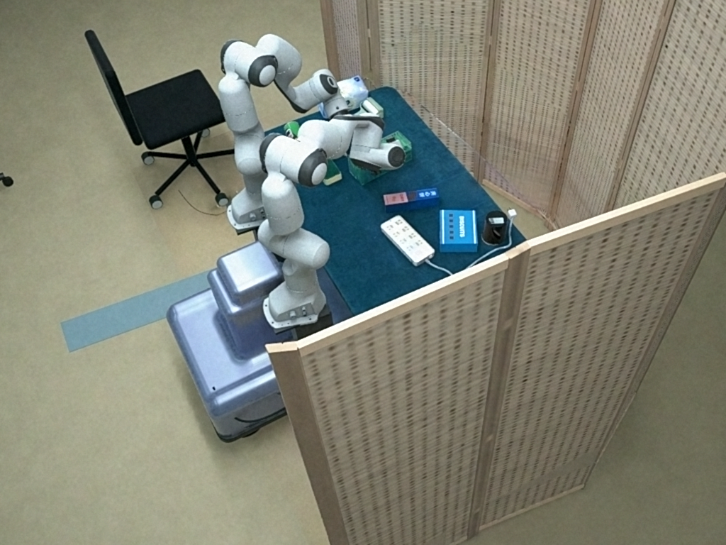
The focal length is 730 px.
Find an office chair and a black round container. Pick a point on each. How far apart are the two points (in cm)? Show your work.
Office chair: at (163, 114), depth ≈ 370.1 cm
Black round container: at (491, 236), depth ≈ 271.5 cm
Offset across the image ≈ 162.5 cm
Depth offset = 370.1 − 271.5 = 98.6 cm
Straight-line distance = √(offset across the image² + depth offset²) = √(162.5² + 98.6²) = 190.1 cm
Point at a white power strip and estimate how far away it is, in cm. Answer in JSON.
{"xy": [419, 255], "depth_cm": 270.0}
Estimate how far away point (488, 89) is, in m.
3.432
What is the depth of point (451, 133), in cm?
372.1
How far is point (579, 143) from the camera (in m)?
3.133
